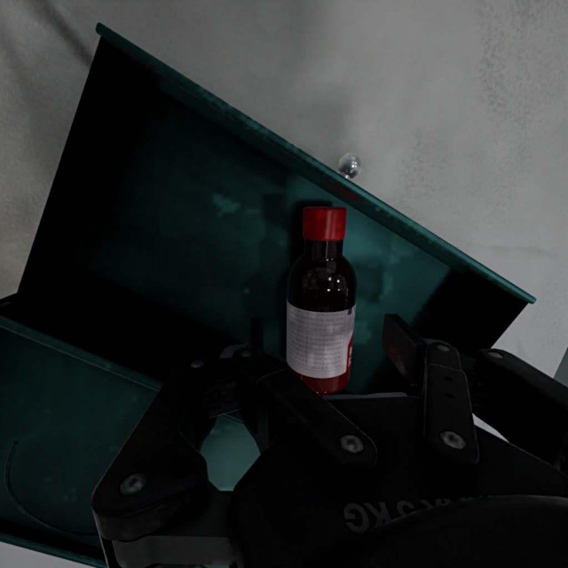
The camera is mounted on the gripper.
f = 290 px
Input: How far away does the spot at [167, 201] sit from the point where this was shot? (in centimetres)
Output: 18.5 cm
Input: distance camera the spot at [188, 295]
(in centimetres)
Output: 20.5 cm
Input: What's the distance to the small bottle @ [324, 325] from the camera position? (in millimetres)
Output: 169 mm
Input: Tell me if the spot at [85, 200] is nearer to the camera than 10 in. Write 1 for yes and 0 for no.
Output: 1
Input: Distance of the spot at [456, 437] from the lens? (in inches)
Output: 2.8 in
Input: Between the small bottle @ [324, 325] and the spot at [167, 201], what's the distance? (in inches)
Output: 4.9 in
